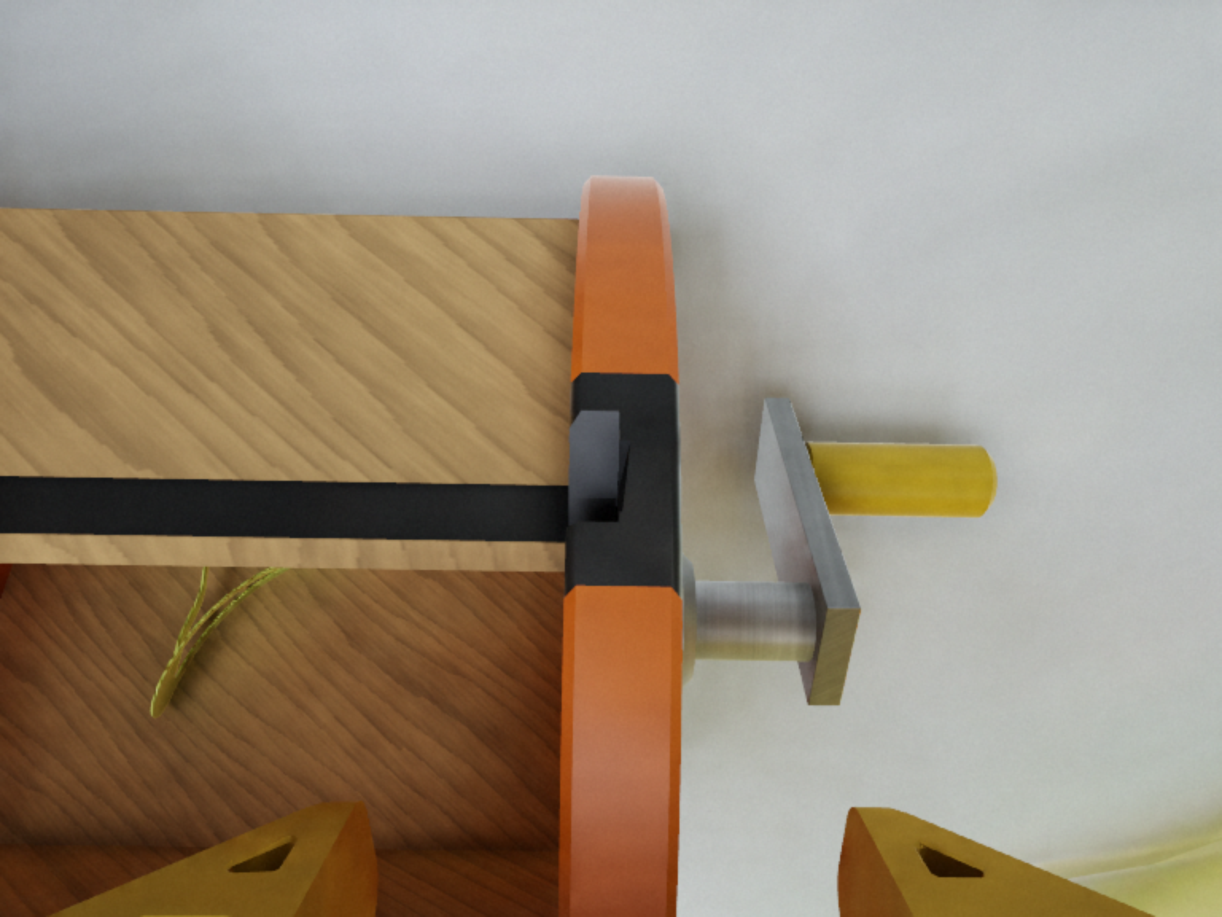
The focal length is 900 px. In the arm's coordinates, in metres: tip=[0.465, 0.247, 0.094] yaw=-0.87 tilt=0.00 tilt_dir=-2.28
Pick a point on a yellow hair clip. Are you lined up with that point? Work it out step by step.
Yellow hair clip: at (163, 694)
Going straight down, the gripper lands at: (608, 426)
Error right in the image ≈ -0.087 m
Error up in the image ≈ -0.039 m
Image right, in the arm's axes = (cos(yaw), sin(yaw)) = (cos(-0.87), sin(-0.87)) = (0.645, -0.764)
Image up, in the arm's axes = (-sin(yaw), cos(yaw)) = (0.764, 0.645)
Move = error right × image right + error up × image up = -0.087 × (0.645, -0.764) + (-0.039) × (0.764, 0.645) = (-0.086, 0.041) m
New position = tip + move = (0.465, 0.247) + (-0.086, 0.041) = (0.379, 0.288) m
Length of the move = √((-0.086)² + 0.041²) = 0.095 m
Lined up (within 0.02 m)? 0.095 ≥ 0.02, so no
